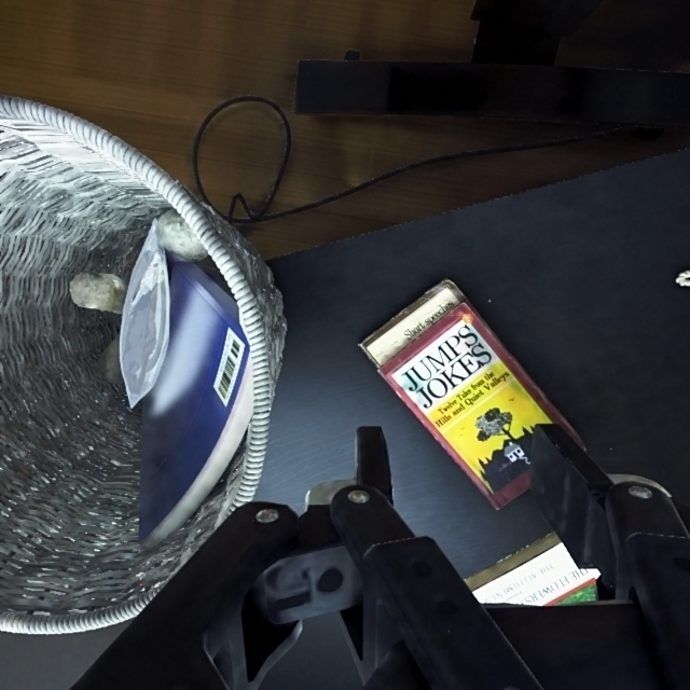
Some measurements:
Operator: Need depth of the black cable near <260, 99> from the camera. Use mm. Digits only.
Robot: 958
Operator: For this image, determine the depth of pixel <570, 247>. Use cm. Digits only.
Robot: 53.0
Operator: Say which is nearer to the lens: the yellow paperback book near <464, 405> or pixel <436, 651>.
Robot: pixel <436, 651>
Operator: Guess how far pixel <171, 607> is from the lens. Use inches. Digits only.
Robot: 3.4
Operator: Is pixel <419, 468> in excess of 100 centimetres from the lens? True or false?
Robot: False
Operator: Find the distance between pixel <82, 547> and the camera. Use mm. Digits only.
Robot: 378
